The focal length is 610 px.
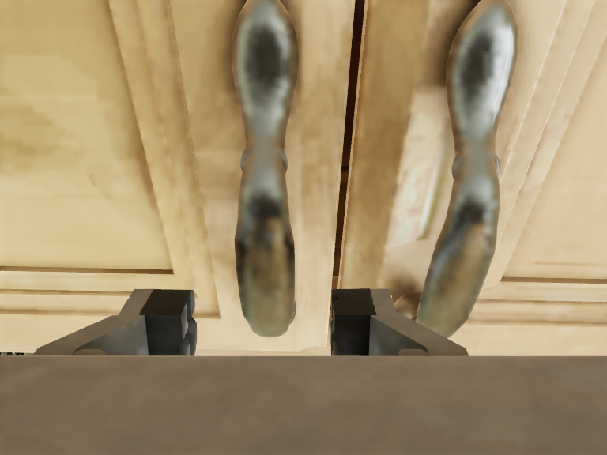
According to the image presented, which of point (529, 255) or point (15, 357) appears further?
point (529, 255)

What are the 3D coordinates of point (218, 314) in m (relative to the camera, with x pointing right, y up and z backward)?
(-0.031, -0.032, -0.224)

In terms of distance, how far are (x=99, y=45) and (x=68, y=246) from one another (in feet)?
0.28

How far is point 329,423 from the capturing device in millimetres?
87

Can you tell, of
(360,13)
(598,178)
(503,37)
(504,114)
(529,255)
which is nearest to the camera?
(503,37)

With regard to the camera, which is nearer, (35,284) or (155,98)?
(155,98)

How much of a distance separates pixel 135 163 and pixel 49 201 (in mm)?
35

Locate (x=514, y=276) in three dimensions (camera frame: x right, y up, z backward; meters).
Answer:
(0.075, -0.017, -0.218)

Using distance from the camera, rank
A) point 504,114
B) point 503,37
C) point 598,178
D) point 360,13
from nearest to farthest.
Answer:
point 503,37 → point 504,114 → point 598,178 → point 360,13

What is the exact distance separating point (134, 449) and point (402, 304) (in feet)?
0.42

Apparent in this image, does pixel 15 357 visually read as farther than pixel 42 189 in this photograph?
No

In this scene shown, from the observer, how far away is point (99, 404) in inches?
3.59

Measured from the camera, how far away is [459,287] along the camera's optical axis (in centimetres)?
15.0

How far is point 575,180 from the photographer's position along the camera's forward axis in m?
0.18

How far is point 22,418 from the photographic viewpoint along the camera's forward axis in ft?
0.29

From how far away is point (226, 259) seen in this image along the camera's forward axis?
19.7cm

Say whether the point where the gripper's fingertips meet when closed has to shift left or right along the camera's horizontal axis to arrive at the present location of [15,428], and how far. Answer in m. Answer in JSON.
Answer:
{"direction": "left", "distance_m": 0.030}

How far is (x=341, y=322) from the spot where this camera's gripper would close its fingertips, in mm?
28

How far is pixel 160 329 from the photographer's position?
0.14m

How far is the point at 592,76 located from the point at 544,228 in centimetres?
5.9

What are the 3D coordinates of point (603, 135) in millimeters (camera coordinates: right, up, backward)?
(83, 26, -169)

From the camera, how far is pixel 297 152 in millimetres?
162

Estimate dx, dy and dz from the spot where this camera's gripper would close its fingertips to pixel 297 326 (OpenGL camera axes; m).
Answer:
(0.008, -0.015, -0.068)

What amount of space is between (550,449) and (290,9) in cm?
9.9

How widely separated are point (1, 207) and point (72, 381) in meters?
0.12

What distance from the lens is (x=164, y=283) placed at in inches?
8.62

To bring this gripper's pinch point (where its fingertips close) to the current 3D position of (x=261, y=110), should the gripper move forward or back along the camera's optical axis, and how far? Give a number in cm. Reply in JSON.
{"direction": "back", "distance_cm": 2.5}
